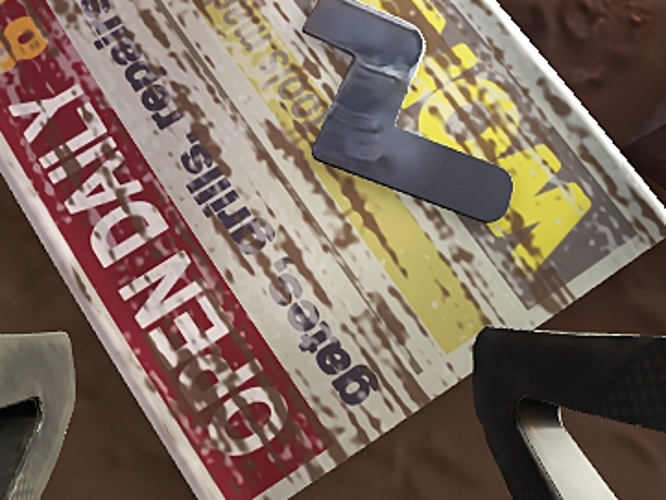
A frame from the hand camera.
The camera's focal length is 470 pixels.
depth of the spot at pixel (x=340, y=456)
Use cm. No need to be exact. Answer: The spot at pixel (x=340, y=456) sits about 23 cm away.
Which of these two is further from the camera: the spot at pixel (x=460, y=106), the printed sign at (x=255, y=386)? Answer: the spot at pixel (x=460, y=106)
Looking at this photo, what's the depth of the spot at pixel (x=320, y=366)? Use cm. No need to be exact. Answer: It's roughly 24 cm from the lens.
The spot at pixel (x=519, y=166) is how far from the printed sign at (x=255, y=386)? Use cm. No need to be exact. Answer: About 19 cm, straight-line.
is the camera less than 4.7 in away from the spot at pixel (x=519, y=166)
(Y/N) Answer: N.
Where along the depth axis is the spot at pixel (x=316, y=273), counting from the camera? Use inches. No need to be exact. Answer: Roughly 10 in from the viewpoint.
